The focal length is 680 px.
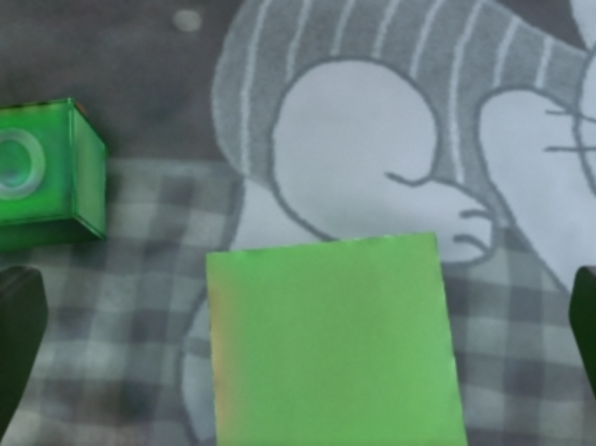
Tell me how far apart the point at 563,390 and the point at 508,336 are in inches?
0.79

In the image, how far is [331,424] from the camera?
0.135m

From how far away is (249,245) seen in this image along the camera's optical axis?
0.635ft

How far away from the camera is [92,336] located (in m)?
0.186

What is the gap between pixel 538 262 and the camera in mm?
193

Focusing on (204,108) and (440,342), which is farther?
(204,108)

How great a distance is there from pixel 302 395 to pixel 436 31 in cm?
12.7

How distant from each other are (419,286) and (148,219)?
3.47 inches

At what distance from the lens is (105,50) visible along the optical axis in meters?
0.210

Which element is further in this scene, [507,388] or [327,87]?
[327,87]

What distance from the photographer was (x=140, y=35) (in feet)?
0.690

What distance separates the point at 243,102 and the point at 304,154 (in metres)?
0.025

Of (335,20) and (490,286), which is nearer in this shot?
(490,286)

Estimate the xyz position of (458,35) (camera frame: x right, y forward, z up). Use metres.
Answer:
(0.050, 0.210, 0.059)

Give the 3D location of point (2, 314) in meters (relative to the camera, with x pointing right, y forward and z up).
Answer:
(-0.042, 0.096, -0.013)

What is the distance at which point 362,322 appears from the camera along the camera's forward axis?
0.139m

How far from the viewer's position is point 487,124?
20.4cm
